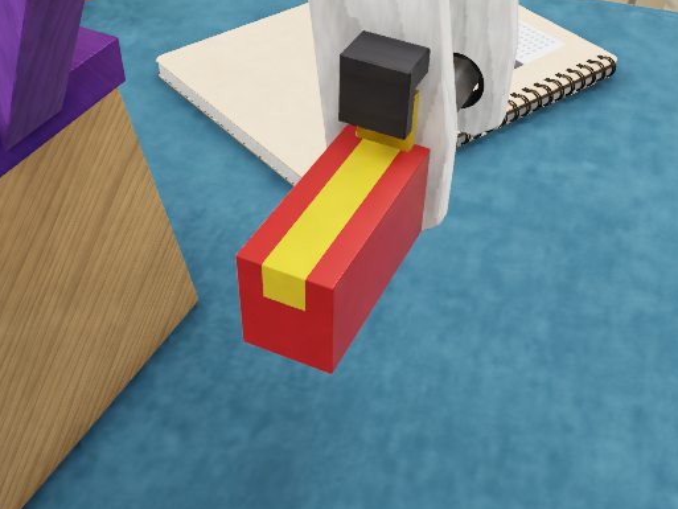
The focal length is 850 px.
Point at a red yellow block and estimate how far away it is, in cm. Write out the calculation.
Location: (362, 228)
Edges: (262, 348), (418, 99)
Apparent size = √((418 − 262)² + (348 − 99)²) = 294 px
Physical size ≈ 4.8 cm
Distance from the camera = focal length × physical size / apparent size = 850 × 4.8 / 294 = 13.9 cm
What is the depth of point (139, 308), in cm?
29.7
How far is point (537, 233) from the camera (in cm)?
38.4
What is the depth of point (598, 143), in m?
0.439
